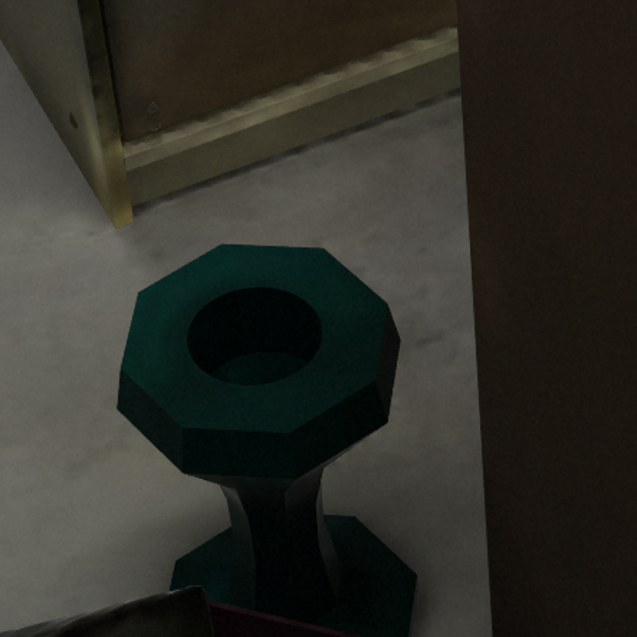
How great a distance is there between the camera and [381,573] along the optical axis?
67.12 inches

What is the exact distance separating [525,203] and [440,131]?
0.684 meters

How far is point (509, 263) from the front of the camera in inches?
52.40

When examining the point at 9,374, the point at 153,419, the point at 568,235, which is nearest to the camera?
the point at 568,235

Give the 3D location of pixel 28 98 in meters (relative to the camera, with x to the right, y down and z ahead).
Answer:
(-0.177, -0.134, 2.012)

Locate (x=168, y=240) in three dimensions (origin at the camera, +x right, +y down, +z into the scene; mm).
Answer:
(-87, -45, 1916)

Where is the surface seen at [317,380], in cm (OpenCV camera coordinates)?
(-0.1, 2.9, 153.8)

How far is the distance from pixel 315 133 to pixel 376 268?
4.54 inches

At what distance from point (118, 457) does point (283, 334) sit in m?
0.228

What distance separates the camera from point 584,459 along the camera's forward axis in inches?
52.15

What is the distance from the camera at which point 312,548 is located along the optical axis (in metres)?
1.650

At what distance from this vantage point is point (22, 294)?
1895 mm

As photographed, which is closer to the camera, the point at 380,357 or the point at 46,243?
the point at 380,357

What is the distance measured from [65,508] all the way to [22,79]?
35.3cm

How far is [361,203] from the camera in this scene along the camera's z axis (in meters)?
1.926

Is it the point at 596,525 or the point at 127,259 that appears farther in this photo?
the point at 127,259

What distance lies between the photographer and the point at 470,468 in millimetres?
1777

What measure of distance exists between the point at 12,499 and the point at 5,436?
47 millimetres

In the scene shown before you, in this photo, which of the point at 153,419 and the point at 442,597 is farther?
the point at 442,597

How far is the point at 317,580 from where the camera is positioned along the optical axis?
1.662 m

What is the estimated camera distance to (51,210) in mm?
1941

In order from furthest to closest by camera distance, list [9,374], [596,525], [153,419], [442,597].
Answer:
[9,374] → [442,597] → [153,419] → [596,525]
